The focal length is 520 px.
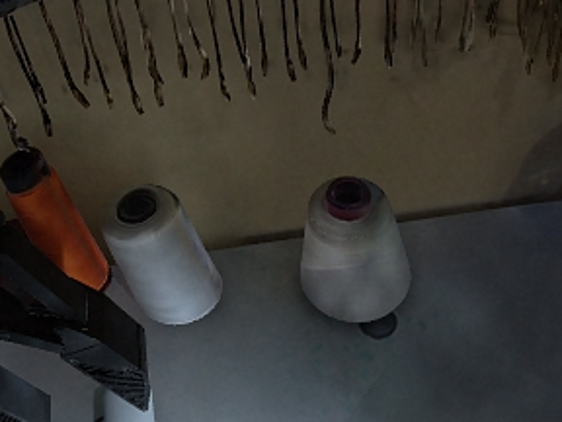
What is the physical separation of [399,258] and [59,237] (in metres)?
0.23

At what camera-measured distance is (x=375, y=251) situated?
308 millimetres

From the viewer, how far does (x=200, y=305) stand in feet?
1.14

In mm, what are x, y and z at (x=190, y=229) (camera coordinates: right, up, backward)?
(-55, -11, -310)

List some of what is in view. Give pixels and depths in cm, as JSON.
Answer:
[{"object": "white thread cone", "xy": [356, 260], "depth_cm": 30.9}]

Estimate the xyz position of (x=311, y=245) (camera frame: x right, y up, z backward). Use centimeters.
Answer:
(1.9, -2.1, -32.3)

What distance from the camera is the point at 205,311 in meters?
0.35

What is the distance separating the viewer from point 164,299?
1.080ft

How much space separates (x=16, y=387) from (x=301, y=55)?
24.4 centimetres

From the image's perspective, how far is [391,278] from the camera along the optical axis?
1.072ft

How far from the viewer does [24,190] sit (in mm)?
297

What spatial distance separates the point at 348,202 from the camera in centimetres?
31.6

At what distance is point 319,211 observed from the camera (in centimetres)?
31.4
